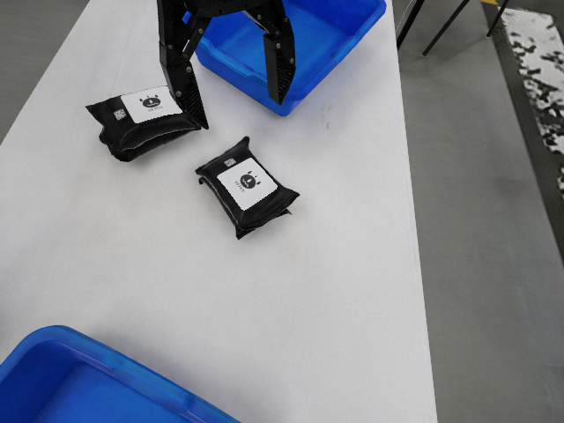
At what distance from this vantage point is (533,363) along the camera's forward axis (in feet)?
3.828

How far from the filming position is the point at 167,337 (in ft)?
1.190

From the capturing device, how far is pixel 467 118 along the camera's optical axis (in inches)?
65.49

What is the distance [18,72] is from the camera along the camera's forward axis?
55.13 inches

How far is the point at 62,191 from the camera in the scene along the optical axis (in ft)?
1.375

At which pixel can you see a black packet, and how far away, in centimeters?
(138, 114), 40.2 centimeters

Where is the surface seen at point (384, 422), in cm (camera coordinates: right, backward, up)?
(11.7, -35.6, -24.1)

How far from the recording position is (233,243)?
1.380 ft

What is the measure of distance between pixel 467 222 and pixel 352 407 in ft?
4.210

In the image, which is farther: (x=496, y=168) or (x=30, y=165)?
(x=496, y=168)

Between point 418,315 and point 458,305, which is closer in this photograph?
point 418,315

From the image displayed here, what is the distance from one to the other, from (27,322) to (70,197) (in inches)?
6.18

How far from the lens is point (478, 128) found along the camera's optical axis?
1.644 metres

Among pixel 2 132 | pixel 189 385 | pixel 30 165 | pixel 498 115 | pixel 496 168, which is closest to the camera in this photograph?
pixel 189 385

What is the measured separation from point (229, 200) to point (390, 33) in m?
0.543

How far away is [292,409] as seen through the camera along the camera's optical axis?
349mm

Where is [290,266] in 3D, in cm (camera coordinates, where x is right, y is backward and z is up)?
(1.1, -41.8, -7.4)

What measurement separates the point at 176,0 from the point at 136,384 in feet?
1.097
